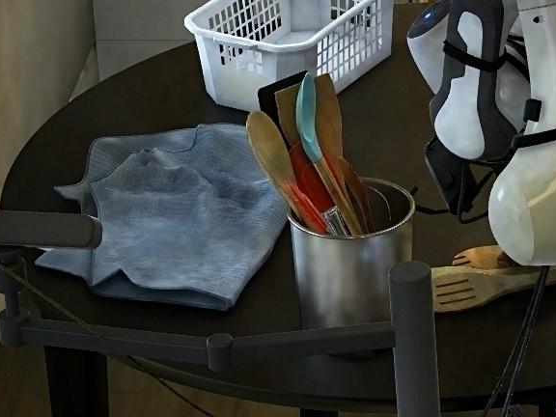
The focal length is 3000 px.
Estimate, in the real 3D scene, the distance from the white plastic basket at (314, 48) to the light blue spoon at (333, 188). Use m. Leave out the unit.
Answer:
0.55
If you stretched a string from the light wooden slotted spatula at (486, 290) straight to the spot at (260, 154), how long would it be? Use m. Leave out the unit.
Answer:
0.35
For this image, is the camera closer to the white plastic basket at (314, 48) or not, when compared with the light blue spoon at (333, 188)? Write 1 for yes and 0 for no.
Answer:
0
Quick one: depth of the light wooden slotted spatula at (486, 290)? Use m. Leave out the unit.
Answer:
3.48
